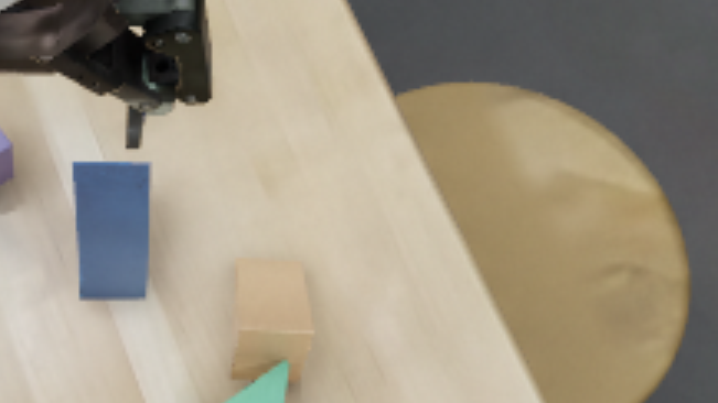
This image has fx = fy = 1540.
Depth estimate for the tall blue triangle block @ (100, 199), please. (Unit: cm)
75.0 cm.
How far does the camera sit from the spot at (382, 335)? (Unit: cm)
86.5 cm.
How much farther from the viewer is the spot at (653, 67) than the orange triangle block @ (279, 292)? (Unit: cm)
139.3 cm.
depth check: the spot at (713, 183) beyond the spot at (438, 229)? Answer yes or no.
Yes.
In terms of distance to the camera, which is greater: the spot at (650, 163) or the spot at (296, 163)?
The spot at (650, 163).
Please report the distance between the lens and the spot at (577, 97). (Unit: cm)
217.9 cm.
